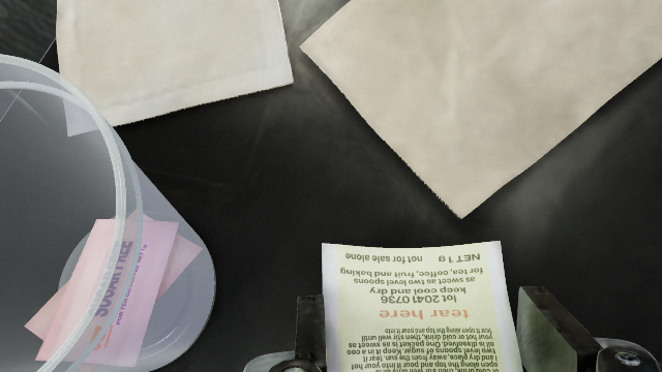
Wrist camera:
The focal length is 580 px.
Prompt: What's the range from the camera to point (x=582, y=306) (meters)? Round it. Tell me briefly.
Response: About 0.22 m from the camera.

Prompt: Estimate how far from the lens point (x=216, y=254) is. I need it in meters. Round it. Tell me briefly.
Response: It's about 0.24 m away.

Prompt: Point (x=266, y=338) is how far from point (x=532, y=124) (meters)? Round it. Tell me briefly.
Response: Around 0.14 m, point to point.

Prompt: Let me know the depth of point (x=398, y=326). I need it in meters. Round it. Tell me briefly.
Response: Point (x=398, y=326) sits about 0.17 m away.

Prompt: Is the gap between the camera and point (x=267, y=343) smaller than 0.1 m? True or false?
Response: False

